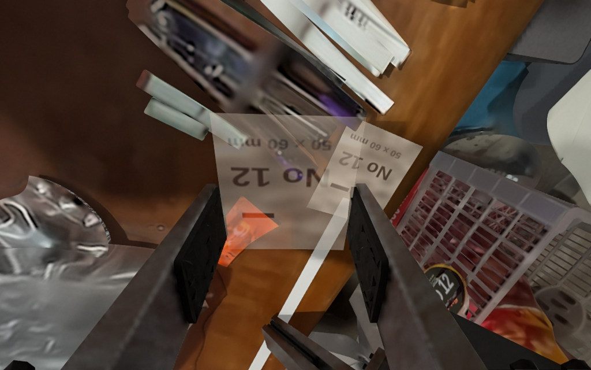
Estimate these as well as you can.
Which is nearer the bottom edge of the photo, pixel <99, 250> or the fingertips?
pixel <99, 250>
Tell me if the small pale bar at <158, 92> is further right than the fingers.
no
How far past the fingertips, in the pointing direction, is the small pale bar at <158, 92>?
~3.6 cm
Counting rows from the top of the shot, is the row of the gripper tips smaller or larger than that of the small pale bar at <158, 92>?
larger
